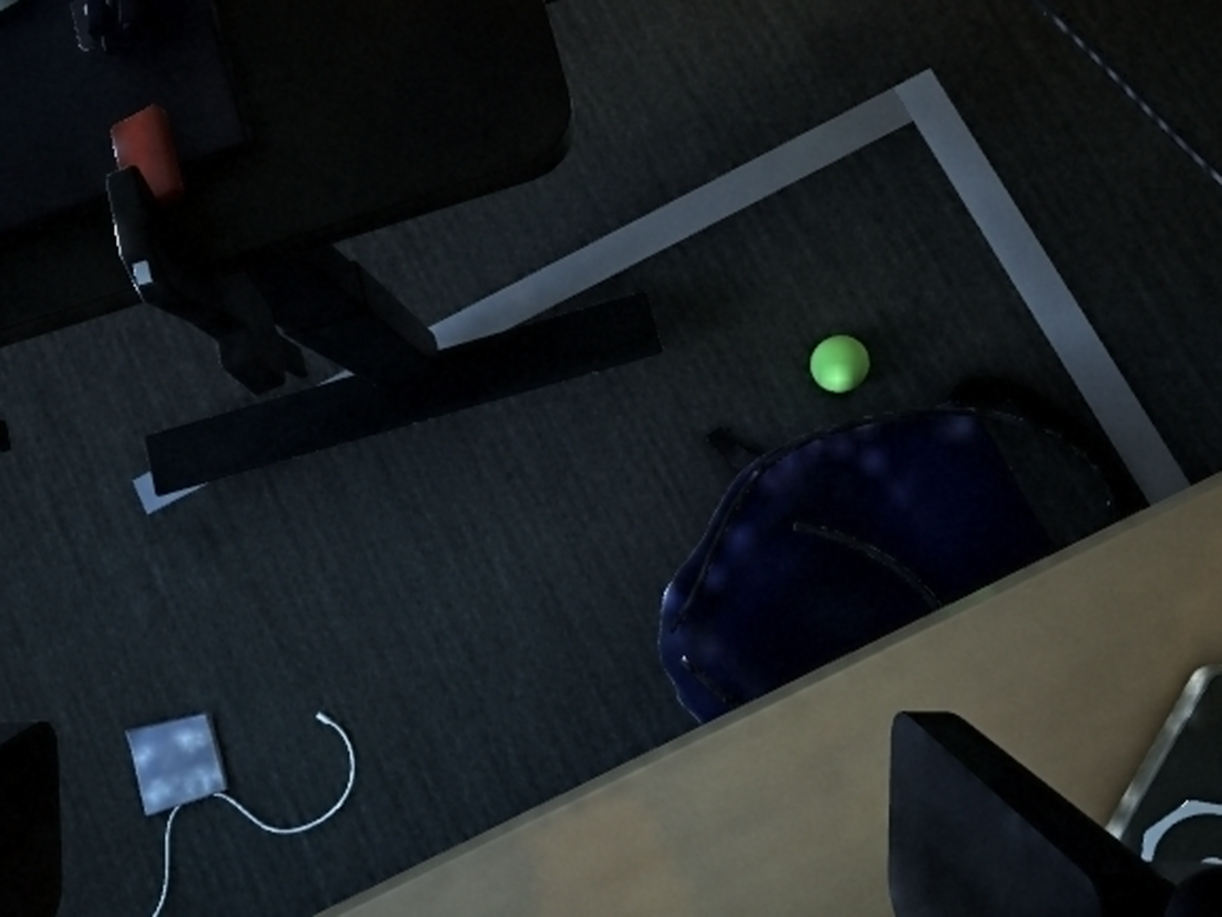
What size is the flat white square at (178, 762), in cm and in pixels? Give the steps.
Actual size ≈ 11.2 cm
Endpoints: (135, 773), (220, 752)
Size in the image = √((220 - 135)² + (773 - 752)²) = 88 px
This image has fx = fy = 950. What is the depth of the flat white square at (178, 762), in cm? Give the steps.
Distance from the camera = focal length × actual size / size in the image = 950 × 11.2 / 88 = 120.9 cm
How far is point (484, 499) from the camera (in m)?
1.16
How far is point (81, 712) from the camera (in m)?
1.19
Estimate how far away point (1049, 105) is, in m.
1.13
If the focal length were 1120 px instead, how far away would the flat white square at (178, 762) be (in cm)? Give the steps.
Distance from the camera = focal length × actual size / size in the image = 1120 × 11.2 / 88 = 142.5 cm
